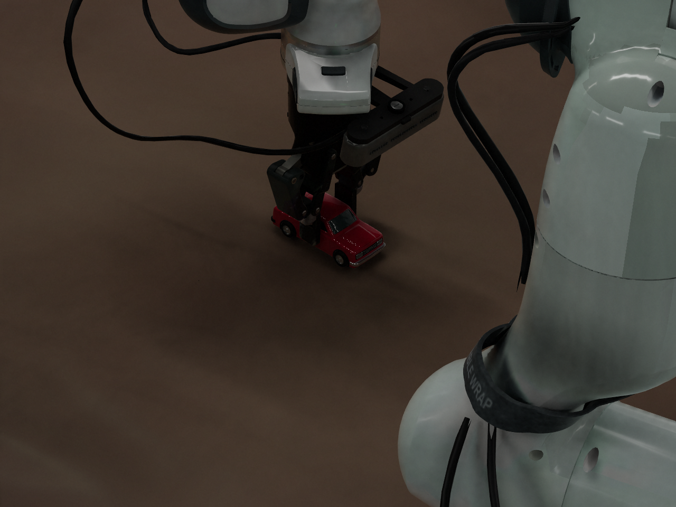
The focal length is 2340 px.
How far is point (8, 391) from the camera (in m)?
2.059
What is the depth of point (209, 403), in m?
2.045
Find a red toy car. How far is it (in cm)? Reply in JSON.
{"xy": [341, 241], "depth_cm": 217.0}
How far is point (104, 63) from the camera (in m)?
2.436
